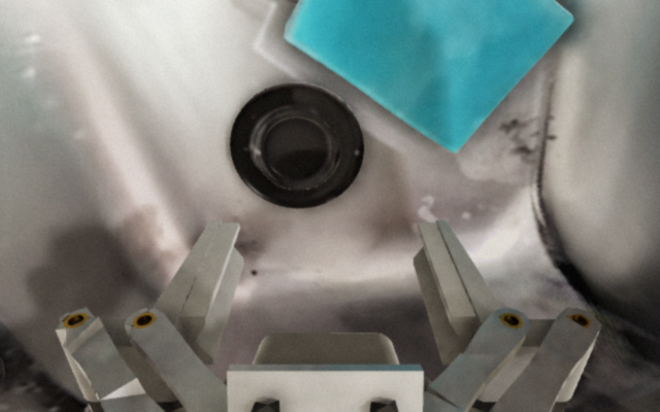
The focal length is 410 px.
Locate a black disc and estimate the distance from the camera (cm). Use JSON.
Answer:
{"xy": [319, 156], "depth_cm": 25.5}

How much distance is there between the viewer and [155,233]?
0.26 metres

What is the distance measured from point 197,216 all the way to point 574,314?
223mm

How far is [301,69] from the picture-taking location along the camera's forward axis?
23.5 cm

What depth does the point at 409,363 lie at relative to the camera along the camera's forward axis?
23.0cm

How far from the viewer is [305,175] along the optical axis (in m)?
0.26

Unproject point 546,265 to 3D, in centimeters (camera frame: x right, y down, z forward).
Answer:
(13.4, 3.7, 25.7)

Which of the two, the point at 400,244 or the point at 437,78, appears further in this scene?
the point at 400,244

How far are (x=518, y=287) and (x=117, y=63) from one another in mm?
263

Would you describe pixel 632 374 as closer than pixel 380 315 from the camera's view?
Yes

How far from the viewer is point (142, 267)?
0.25 meters

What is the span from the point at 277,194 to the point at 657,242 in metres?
0.20

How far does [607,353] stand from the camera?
20.6cm

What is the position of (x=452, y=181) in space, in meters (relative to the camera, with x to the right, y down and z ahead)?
(0.079, -0.016, 0.266)

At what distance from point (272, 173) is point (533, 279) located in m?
0.17

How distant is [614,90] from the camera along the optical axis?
0.668ft

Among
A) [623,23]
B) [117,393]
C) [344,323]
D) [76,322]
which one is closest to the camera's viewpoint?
[117,393]

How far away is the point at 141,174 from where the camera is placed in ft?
0.79
